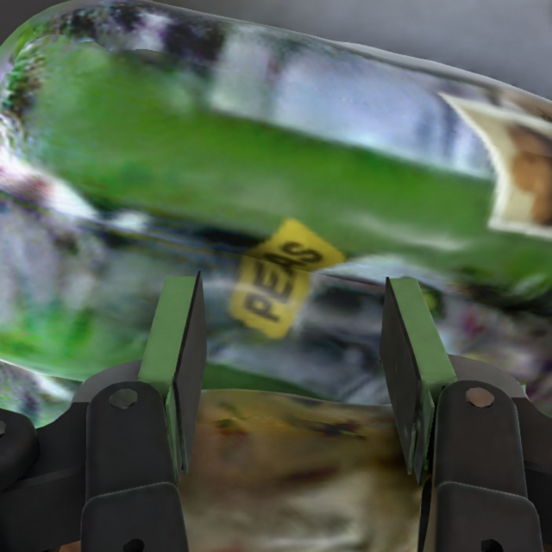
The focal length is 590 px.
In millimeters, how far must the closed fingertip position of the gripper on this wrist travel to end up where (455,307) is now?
42

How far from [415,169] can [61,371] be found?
100mm

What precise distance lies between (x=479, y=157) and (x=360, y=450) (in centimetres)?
7.0

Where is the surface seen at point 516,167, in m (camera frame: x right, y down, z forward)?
(0.054, -0.024, 0.132)

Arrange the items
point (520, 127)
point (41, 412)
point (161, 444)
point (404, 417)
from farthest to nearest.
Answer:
point (41, 412) → point (520, 127) → point (404, 417) → point (161, 444)

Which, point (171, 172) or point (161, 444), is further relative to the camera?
point (171, 172)

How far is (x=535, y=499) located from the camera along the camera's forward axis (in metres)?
0.090

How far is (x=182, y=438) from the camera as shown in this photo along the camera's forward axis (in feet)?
0.346

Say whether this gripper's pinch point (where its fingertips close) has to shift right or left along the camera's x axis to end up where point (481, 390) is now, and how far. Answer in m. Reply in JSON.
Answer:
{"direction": "right", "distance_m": 0.028}

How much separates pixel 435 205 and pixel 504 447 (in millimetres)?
63

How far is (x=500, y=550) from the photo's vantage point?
65 millimetres

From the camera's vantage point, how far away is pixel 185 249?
140mm

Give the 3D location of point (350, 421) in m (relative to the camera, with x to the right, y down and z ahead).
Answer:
(0.017, 0.033, 0.131)

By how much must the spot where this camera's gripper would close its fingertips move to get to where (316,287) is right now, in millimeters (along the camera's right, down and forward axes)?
(6, -6, 8)

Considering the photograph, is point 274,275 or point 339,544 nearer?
point 339,544

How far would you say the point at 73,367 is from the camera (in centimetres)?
14.8

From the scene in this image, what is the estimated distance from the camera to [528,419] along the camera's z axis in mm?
95

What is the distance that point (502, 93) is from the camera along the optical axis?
0.144 metres

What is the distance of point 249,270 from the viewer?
5.62 inches

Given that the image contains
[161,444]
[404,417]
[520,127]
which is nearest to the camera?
[161,444]

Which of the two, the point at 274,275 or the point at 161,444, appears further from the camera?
the point at 274,275

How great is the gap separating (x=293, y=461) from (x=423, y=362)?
1.44 inches

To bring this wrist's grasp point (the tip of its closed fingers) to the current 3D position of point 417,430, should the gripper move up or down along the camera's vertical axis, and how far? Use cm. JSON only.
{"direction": "down", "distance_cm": 1.9}

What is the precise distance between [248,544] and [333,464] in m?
0.023

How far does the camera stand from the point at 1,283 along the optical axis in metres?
0.135

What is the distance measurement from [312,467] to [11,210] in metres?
0.089

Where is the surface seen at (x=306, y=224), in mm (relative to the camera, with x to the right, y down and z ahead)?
(7, -12, 133)
